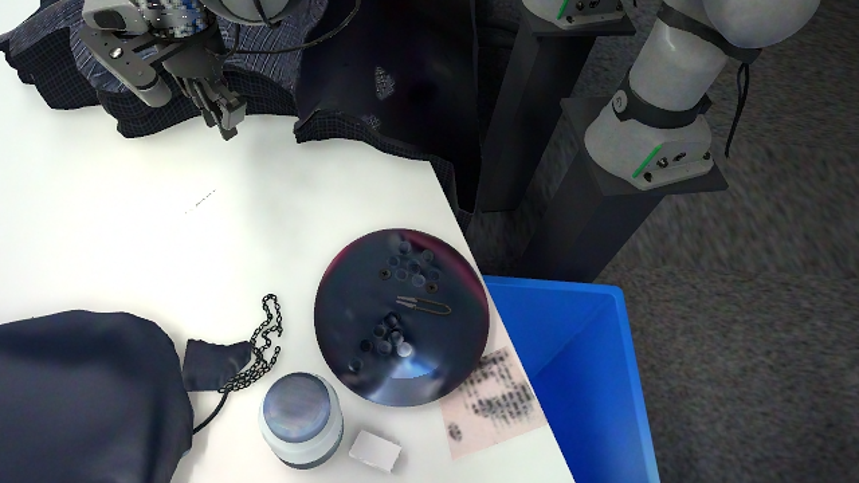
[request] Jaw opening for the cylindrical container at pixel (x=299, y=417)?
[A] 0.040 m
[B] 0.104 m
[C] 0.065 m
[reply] C
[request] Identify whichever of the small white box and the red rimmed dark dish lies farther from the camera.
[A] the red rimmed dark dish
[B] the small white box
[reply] A
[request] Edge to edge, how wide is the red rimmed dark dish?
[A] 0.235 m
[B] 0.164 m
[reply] A
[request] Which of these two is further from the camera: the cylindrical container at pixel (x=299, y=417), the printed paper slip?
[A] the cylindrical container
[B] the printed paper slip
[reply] B
